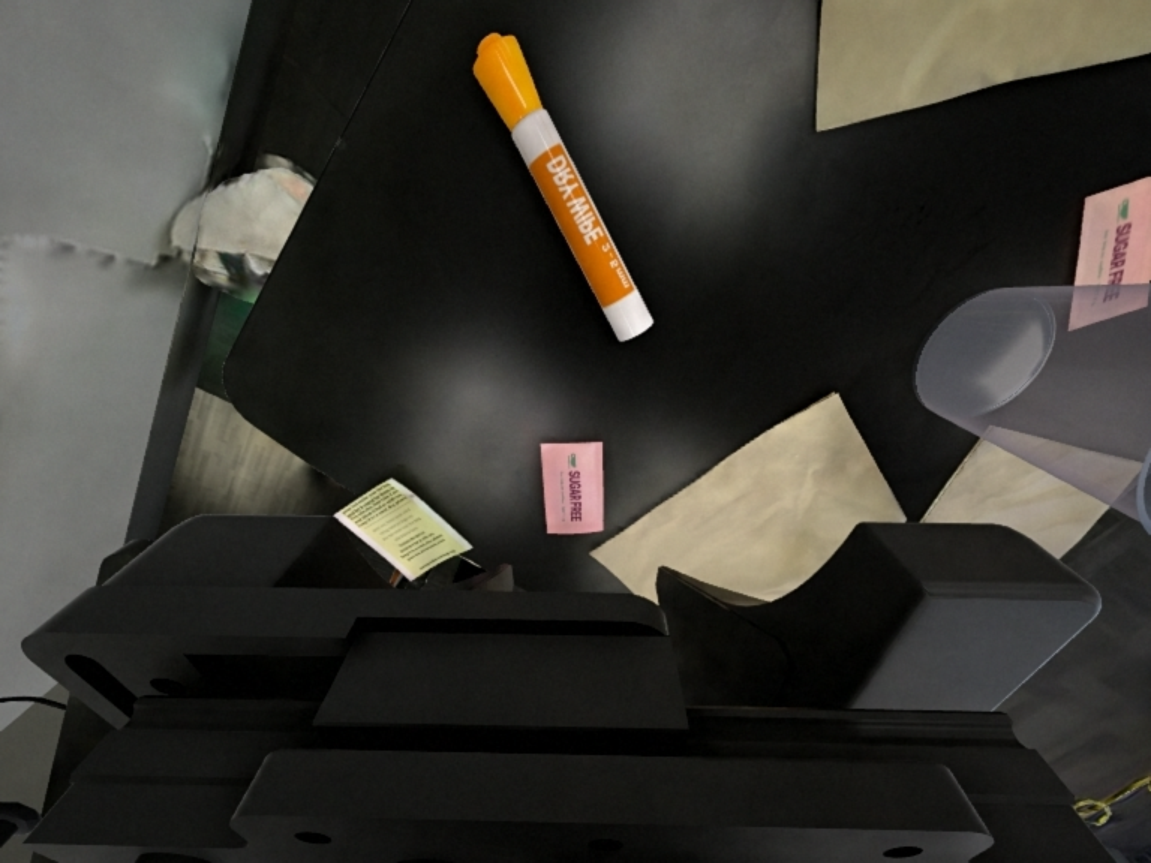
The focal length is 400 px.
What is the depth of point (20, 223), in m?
0.627
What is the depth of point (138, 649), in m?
0.036
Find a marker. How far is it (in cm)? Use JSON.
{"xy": [567, 189], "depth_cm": 15.7}
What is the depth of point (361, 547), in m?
1.460
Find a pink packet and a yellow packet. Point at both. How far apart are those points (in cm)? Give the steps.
Pink packet: pixel (565, 472), depth: about 22.4 cm
Yellow packet: pixel (387, 504), depth: about 22.8 cm
Difference across the image: about 10.4 cm
Depth difference = 22.8 - 22.4 = 0.4 cm
Total distance = sqrt(difference across the image^2 + depth difference^2) = sqrt(10.4^2 + 0.4^2) = 10.4 cm
